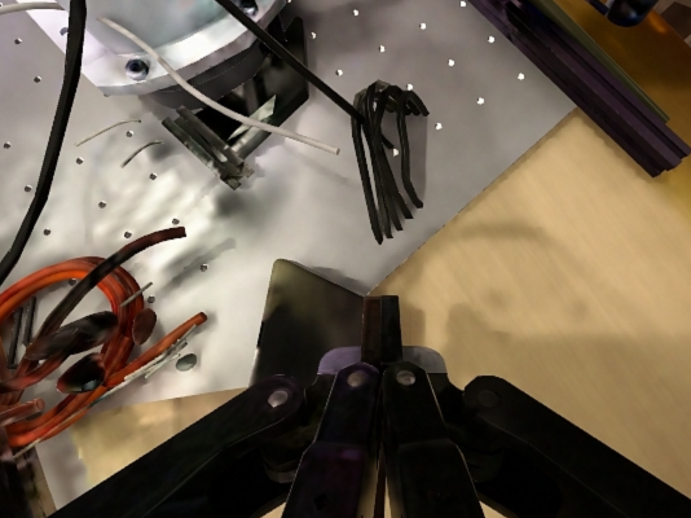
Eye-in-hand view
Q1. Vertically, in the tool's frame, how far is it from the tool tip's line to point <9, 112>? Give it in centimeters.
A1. Up by 7.5 cm.

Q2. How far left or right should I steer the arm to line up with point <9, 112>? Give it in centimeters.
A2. Left by 28.3 cm.

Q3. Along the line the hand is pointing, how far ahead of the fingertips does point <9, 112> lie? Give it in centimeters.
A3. 15.9 cm.

